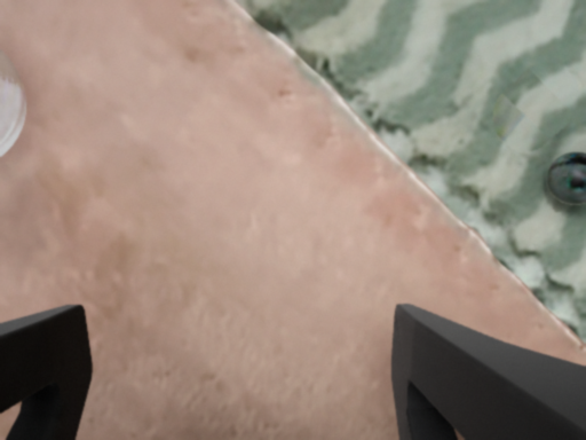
Of pixel x=291, y=283 and pixel x=47, y=432, the lower depth value goes to pixel x=47, y=432.
The range from the camera to pixel x=537, y=40 is 16 cm.
The distance separating pixel x=425, y=204 and pixel x=556, y=214 is roughly 4 cm.
The image puts pixel x=156, y=69 at a depth of 14 cm.
From the lens, pixel x=556, y=214 is about 16 cm away.
